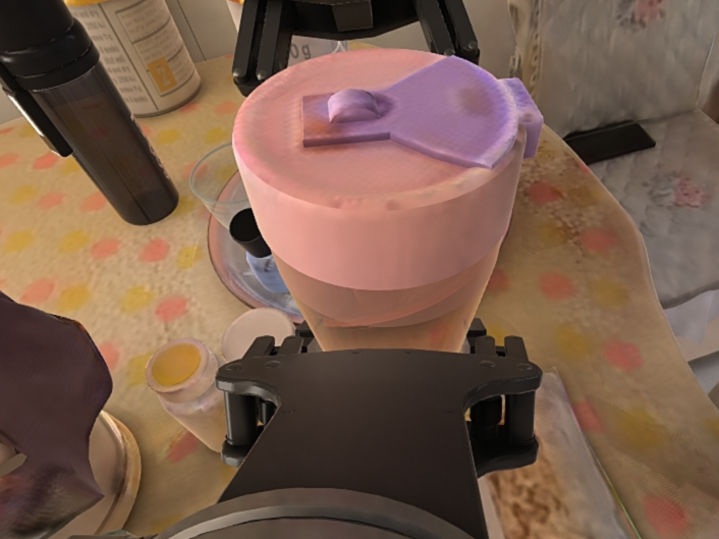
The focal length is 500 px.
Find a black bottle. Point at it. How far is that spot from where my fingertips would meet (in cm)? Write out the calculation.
Where the fingertips would meet: pixel (392, 340), depth ≈ 20.7 cm
Black bottle: pixel (97, 123), depth ≈ 47.0 cm
Forward = object depth - fingertip depth = 47.0 - 20.7 = 26.3 cm
Right of the fingertips ≈ -29.4 cm
Down from the fingertips ≈ -18.1 cm
Distance = √(forward² + right² + down²) = √(26.3² + (-29.4)² + (-18.1)²) = 43.4 cm
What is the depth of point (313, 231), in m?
0.11
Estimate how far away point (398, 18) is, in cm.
22.8
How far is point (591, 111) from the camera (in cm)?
100.6
